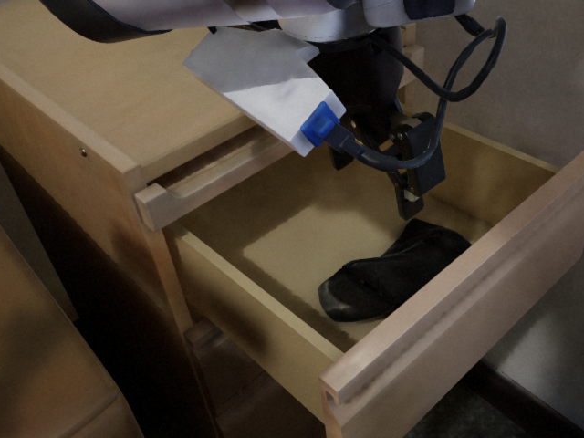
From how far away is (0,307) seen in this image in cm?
46.4

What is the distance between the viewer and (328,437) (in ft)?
1.540

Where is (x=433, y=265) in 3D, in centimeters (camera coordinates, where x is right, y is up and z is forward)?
(14.4, -4.8, 60.4)

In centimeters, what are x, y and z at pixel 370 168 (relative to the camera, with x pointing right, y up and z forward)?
(10.9, 7.0, 82.7)

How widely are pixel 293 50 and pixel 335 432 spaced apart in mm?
279

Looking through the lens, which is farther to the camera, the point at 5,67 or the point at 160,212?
the point at 5,67

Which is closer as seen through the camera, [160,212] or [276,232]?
[160,212]

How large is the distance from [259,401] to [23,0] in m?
0.681

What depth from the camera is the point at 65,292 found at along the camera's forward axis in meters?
1.220

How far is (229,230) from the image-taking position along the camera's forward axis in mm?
757

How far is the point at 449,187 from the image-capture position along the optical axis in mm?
737

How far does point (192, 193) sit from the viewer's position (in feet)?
1.836

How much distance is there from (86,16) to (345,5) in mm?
125

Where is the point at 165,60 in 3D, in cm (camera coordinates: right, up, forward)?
(-14.5, 18.3, 69.7)

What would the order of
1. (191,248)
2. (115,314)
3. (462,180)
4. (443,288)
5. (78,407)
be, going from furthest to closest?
(115,314) > (462,180) > (191,248) > (443,288) > (78,407)

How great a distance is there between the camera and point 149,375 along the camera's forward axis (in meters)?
0.962

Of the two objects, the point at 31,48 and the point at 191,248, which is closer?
the point at 191,248

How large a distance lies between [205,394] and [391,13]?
20.78 inches

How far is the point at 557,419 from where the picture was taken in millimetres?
992

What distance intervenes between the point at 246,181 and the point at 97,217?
0.224 meters

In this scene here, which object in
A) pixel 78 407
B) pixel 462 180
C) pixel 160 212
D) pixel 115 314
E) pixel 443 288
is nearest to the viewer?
pixel 78 407

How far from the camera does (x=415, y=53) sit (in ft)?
2.288

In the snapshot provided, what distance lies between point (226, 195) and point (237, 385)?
24.8 cm
